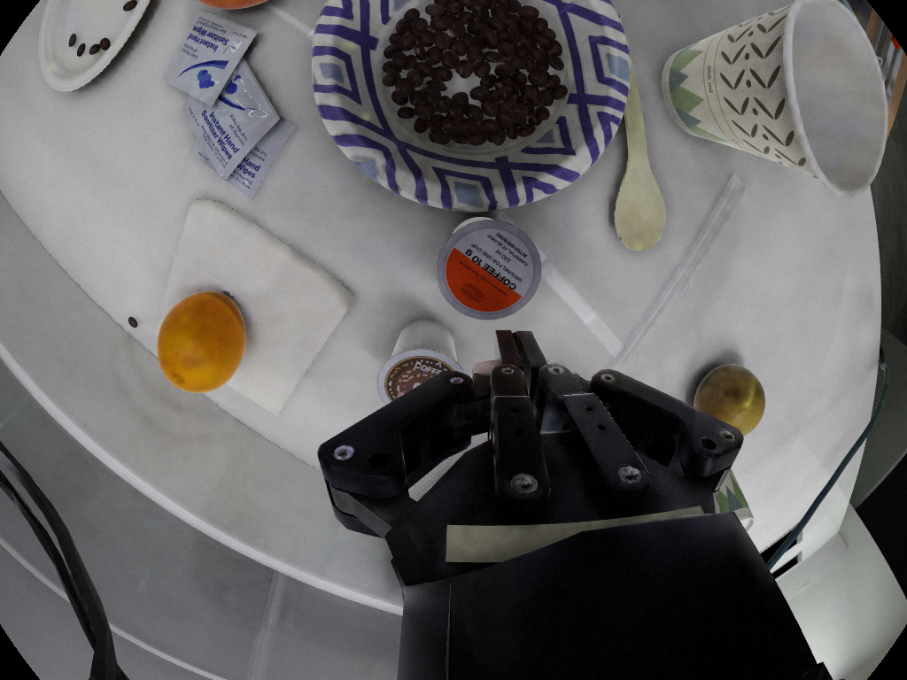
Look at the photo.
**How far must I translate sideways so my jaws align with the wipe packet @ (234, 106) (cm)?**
Left by 15.1 cm

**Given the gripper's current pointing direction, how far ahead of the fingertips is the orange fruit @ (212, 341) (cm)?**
About 1.4 cm

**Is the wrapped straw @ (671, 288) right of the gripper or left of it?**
Right

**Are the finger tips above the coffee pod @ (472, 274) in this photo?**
No

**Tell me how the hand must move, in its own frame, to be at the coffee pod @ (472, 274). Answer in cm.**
Left by 1.9 cm, then up by 3.3 cm, then forward by 1.2 cm

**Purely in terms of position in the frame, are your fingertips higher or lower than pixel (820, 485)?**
Higher

